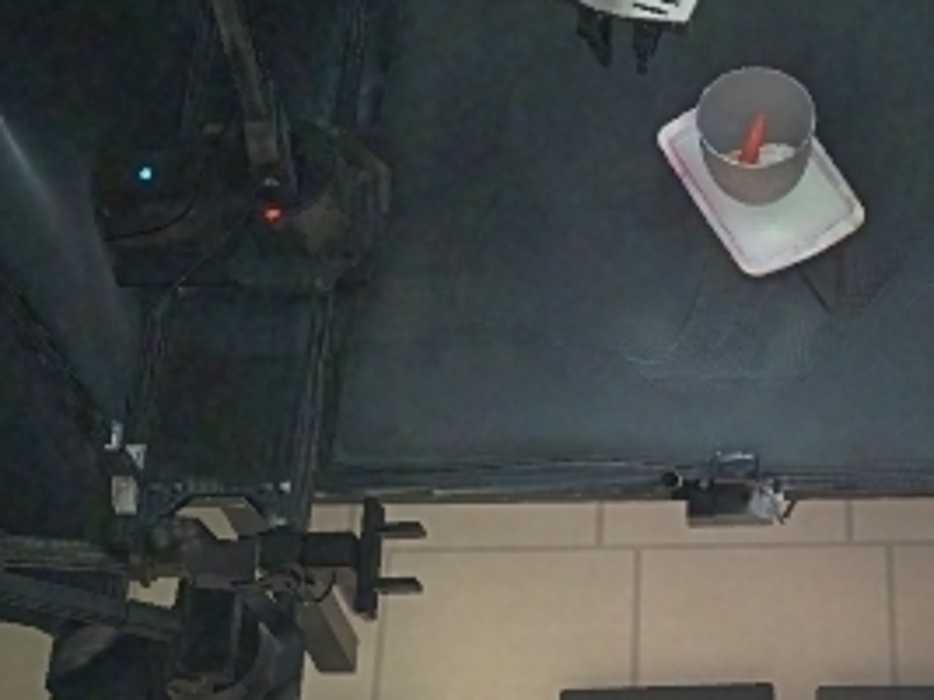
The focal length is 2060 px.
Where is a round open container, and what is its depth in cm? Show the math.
Position in the image: (757, 96)
Edge pixels: (755, 67), (755, 206)
Apparent span = 206 - 67 = 139 px
Real span ≈ 14.6 cm
Depth = focal length × real span / apparent span = 2060 × 14.6 / 139 = 216.4 cm
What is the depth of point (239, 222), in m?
2.086
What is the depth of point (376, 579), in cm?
168.6
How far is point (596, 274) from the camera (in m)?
2.158
